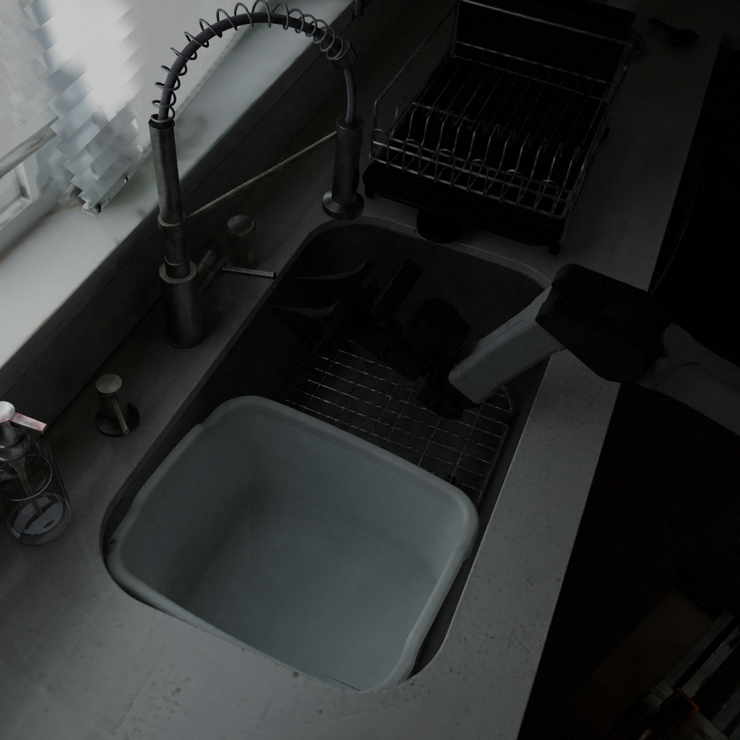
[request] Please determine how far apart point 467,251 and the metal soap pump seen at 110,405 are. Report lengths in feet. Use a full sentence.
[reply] Point 467,251 and the metal soap pump seen at 110,405 sit about 2.0 feet from each other.
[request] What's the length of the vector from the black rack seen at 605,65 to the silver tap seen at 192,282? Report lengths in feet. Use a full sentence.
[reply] The distance separating the black rack seen at 605,65 and the silver tap seen at 192,282 is roughly 2.8 feet.
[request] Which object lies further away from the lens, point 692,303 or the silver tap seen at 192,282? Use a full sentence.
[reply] Comparing how far point 692,303 and the silver tap seen at 192,282 are from the camera, the farther is point 692,303.
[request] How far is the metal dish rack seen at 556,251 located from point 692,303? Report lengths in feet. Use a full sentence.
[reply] Measured point to point, the metal dish rack seen at 556,251 and point 692,303 are 4.1 feet apart.
